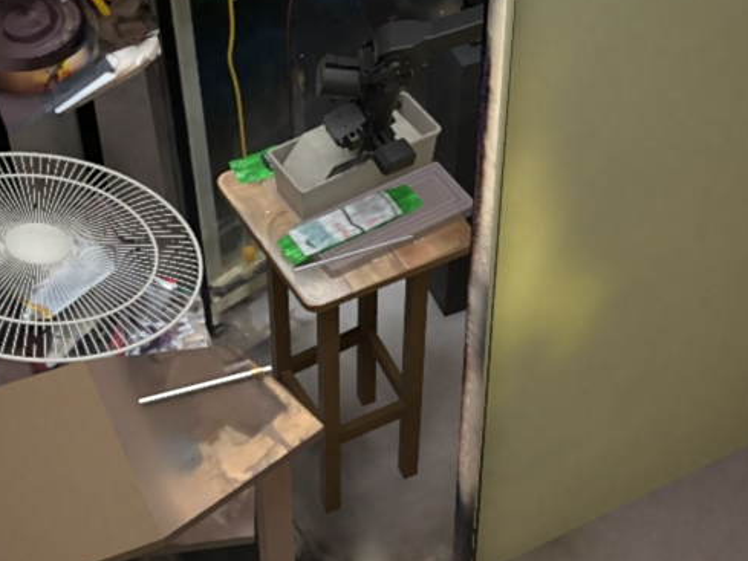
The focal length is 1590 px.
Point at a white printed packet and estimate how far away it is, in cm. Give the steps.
Location: (318, 228)
Edges: (296, 243), (393, 201)
Size in pixels = √((393 − 296)² + (243 − 201)²) = 106 px
Real size ≈ 18.0 cm
Distance from the camera = focal length × real size / size in pixels = 1590 × 18.0 / 106 = 270.0 cm
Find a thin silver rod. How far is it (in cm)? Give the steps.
Location: (204, 385)
Edges: (139, 401), (271, 368)
Size in pixels = √((271 − 139)² + (401 − 368)²) = 136 px
Real size ≈ 18.9 cm
Distance from the camera = focal length × real size / size in pixels = 1590 × 18.9 / 136 = 221.0 cm
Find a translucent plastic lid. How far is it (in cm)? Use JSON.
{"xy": [432, 190], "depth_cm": 263.7}
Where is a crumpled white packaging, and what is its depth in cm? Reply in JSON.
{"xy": [95, 80], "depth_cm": 259.1}
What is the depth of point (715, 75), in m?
2.228
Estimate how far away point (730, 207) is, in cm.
250.3
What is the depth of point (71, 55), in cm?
255.3
